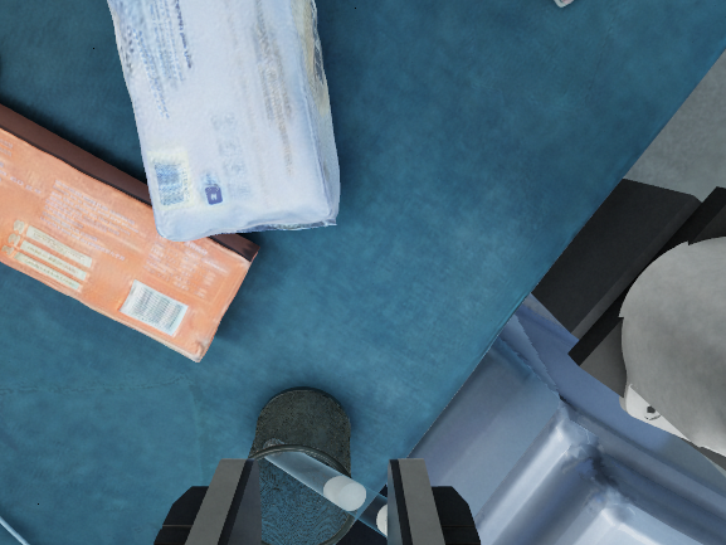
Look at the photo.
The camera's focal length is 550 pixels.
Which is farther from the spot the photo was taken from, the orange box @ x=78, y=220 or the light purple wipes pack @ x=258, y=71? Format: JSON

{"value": "orange box"}

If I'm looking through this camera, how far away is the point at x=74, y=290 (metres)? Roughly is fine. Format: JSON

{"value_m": 0.39}

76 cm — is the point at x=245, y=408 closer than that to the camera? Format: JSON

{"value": true}

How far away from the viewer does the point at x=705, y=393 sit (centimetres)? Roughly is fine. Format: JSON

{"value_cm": 35}

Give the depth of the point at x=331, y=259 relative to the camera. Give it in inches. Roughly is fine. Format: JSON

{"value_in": 17}

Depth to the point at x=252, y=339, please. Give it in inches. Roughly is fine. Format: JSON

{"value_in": 18}

